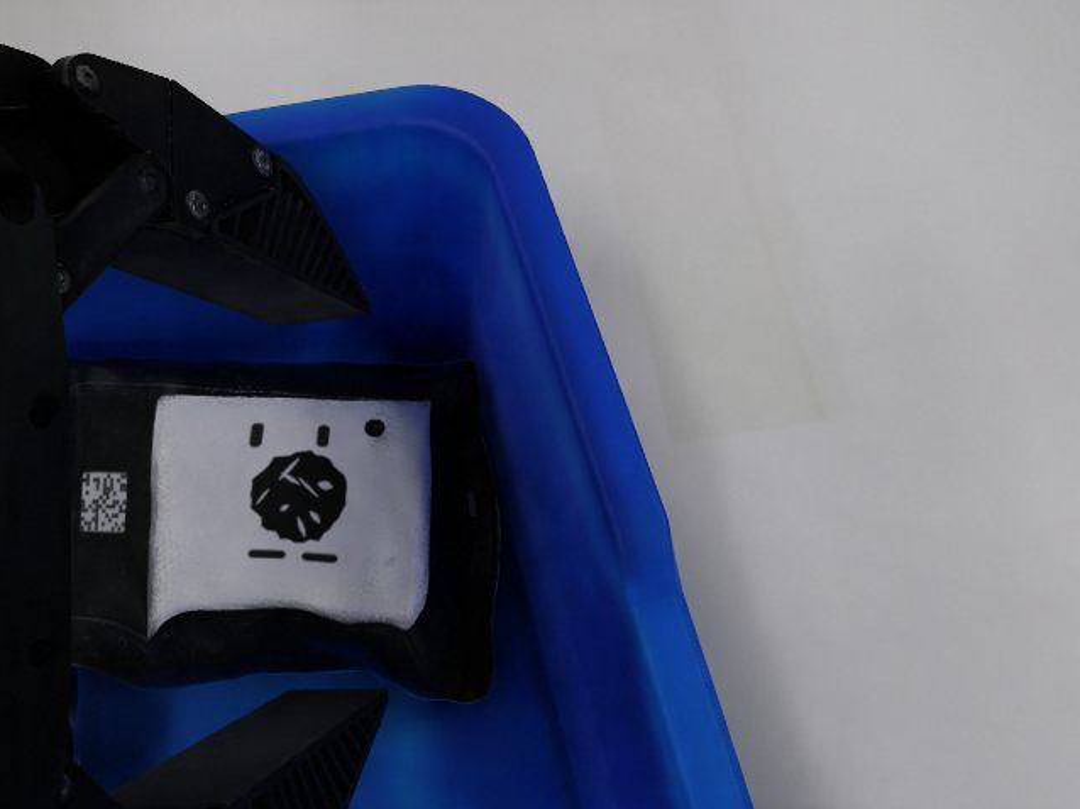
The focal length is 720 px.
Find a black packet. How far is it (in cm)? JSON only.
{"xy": [197, 495], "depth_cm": 17.1}
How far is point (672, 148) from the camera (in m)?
0.26
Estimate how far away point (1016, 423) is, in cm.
22.5
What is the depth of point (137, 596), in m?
0.16
